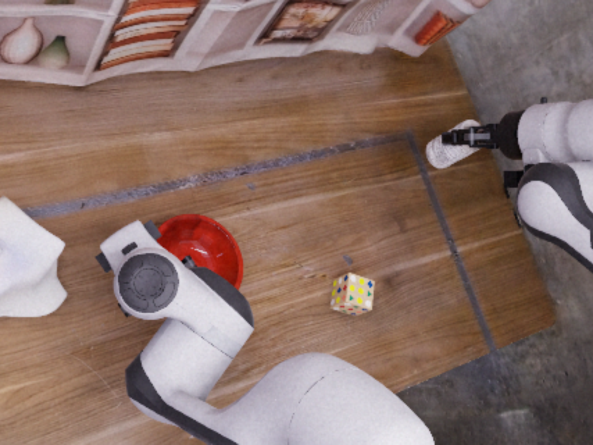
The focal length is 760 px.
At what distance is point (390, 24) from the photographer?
1.568m

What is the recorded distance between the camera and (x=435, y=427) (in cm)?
206.5

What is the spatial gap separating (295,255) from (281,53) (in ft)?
1.306

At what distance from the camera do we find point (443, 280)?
155.2 centimetres

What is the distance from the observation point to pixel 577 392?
65.94 inches

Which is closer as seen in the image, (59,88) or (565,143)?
(565,143)

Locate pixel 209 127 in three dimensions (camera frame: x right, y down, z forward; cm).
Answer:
(-16.0, -17.4, 138.2)

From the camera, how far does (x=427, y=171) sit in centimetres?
162.4

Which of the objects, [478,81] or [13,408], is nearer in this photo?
[13,408]

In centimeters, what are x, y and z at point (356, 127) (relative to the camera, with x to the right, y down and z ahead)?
(12.3, -19.6, 156.2)

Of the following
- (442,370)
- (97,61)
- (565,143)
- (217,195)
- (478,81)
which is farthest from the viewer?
(478,81)

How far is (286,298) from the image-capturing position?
135.3 centimetres

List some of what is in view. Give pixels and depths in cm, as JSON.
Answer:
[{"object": "white napkin", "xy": [17, 273], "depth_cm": 104.9}, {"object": "beige patterned cube", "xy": [354, 296], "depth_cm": 135.8}]

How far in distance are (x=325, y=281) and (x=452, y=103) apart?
1.915 feet

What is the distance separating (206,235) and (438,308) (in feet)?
1.718

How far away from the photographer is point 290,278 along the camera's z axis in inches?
53.93

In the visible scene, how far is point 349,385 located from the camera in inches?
27.17

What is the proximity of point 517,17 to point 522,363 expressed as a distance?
0.789 metres
